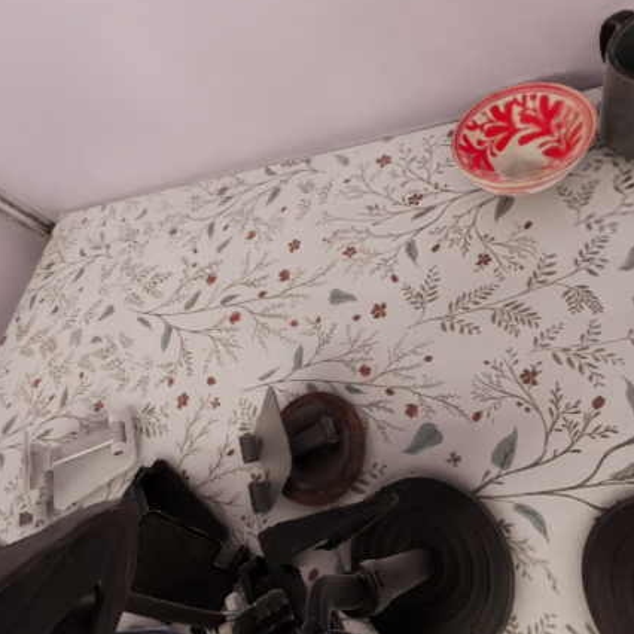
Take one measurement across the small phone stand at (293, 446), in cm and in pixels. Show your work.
True size ~ 11.6 cm
Opposite edges: (241, 453), (365, 437)
Size in the image = sqrt((365 - 241)**2 + (453 - 437)**2) = 125 px
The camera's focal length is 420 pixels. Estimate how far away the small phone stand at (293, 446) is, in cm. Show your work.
Distance from the camera = focal length * true size / size in the image = 420 * 11.6 / 125 = 39.0 cm
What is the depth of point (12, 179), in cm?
69.0
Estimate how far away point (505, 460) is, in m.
0.312
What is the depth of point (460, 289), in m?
0.386
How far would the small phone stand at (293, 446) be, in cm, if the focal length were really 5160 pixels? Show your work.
Distance from the camera = focal length * true size / size in the image = 5160 * 11.6 / 125 = 478.8 cm
